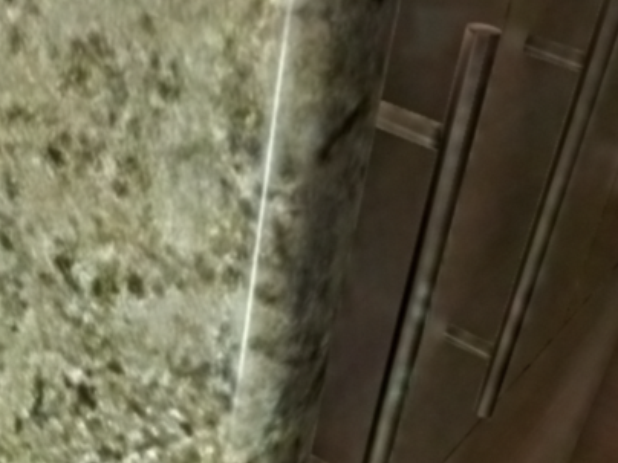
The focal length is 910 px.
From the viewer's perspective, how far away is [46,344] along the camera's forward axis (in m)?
0.253

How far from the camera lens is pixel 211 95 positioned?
0.625 ft

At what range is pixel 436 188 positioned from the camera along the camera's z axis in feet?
0.860

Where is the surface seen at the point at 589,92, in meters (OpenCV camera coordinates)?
(0.109, -0.053, 0.352)

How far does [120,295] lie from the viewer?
228 millimetres

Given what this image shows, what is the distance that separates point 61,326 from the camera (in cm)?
24.6

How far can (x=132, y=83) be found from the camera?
0.663ft

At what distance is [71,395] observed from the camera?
255mm

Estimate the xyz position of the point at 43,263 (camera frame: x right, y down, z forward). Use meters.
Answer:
(-0.069, 0.009, 0.241)

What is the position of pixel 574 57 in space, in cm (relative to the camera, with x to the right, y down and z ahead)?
(10.2, -6.6, 35.2)

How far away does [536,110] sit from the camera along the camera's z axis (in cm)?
40.9

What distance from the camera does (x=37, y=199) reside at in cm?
23.4
